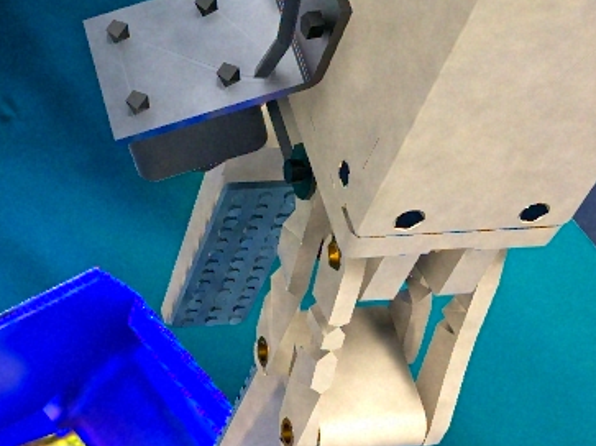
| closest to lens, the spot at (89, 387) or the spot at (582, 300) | The spot at (89, 387). |
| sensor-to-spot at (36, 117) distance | 576 millimetres. |
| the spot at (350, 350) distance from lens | 342 millimetres. |
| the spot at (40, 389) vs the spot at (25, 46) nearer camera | The spot at (40, 389). |
